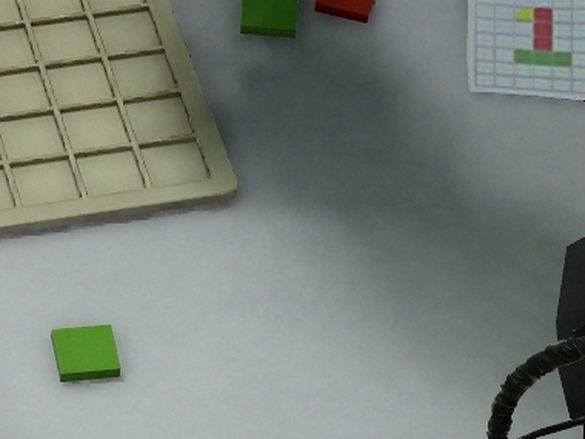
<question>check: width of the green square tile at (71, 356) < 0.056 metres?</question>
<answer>Yep.</answer>
